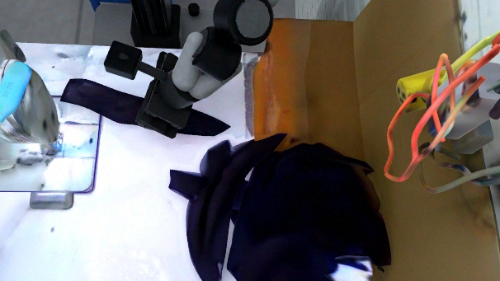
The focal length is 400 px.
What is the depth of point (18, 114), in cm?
51.1
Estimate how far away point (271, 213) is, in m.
0.653
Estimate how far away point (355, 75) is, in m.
0.783
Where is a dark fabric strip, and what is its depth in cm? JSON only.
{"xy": [83, 90], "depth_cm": 72.6}
